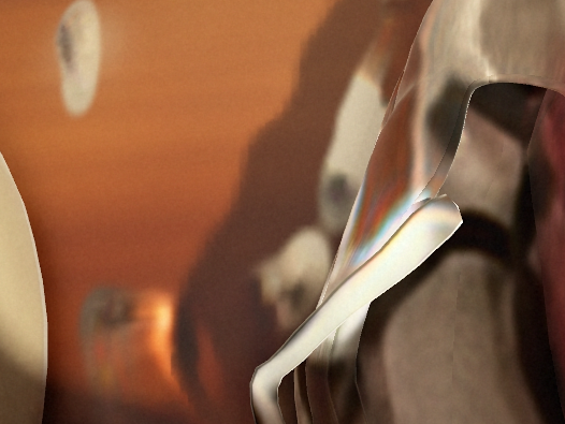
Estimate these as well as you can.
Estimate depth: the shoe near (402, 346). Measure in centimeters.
13.5 centimeters.
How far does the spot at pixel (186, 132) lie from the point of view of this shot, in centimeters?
19.1 centimeters.
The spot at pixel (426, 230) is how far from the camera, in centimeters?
11.5 centimeters.
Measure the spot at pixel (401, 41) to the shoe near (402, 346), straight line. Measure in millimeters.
108 millimeters.
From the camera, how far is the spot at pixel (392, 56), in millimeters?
205 millimeters.
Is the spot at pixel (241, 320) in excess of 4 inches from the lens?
Yes.
